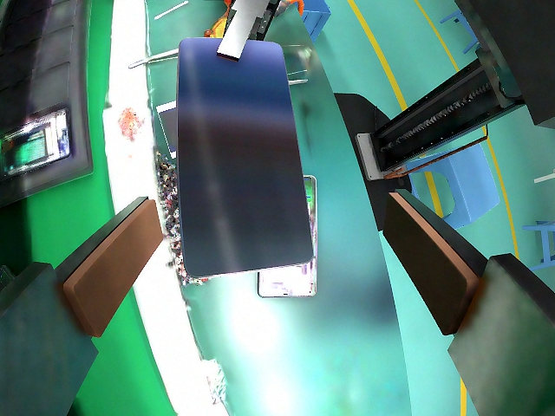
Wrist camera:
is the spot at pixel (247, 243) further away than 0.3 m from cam No.
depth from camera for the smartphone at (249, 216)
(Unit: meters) 0.163 m.
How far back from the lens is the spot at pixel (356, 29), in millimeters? 1532 mm.
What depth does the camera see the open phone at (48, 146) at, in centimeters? 29.7 cm.
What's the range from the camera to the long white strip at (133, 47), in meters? 0.357 m.
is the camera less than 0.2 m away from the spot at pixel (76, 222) No.
